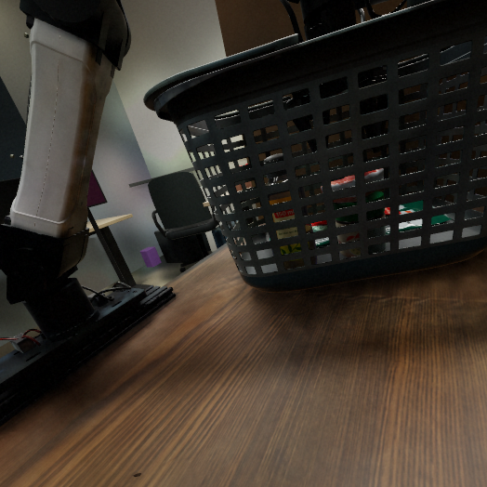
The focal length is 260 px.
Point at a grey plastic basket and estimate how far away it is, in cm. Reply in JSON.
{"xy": [474, 38], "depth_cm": 22.7}
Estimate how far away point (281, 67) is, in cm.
24.4
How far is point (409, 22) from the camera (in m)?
0.224
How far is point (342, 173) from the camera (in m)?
0.285
